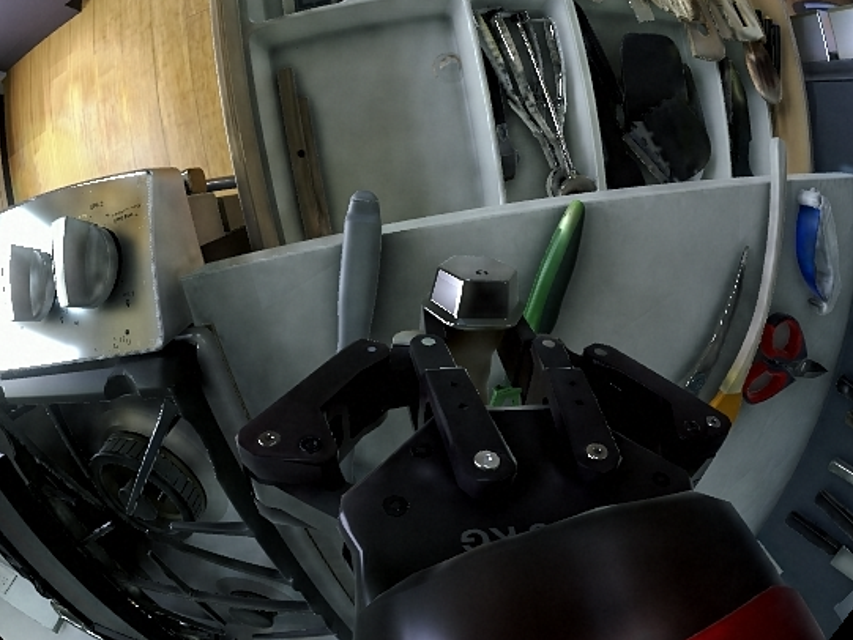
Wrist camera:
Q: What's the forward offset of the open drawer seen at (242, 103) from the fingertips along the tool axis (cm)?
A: It's 13.3 centimeters.
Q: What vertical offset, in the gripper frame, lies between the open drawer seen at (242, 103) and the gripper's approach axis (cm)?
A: Roughly 11.7 centimeters up.
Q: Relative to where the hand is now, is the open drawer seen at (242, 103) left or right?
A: Easy: left.
